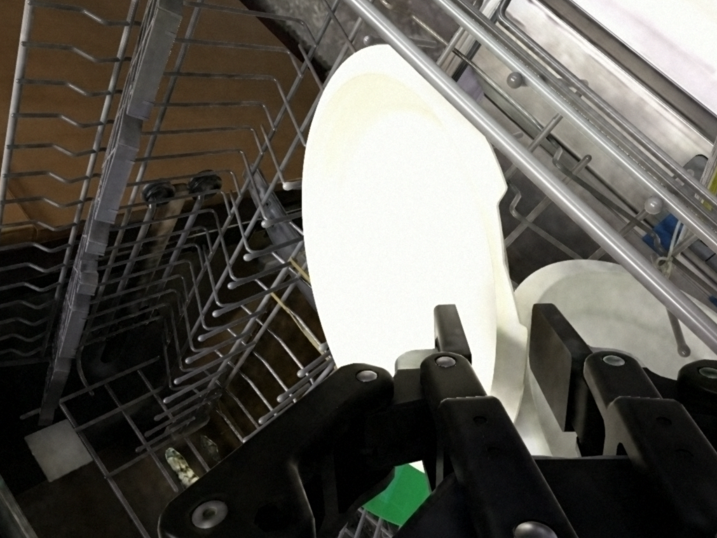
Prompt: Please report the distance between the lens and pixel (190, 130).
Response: 402 mm from the camera.

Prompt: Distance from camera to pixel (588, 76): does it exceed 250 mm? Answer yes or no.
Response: Yes.

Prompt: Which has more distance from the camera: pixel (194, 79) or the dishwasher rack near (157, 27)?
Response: Pixel (194, 79) sits farther back.

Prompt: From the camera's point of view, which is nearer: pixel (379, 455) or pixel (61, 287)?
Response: Pixel (379, 455), I think.

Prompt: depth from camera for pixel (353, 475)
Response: I'd estimate 122 mm.

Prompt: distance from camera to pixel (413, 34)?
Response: Somewhere near 958 mm.

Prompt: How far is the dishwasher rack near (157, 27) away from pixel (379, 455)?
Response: About 210 mm, straight-line.

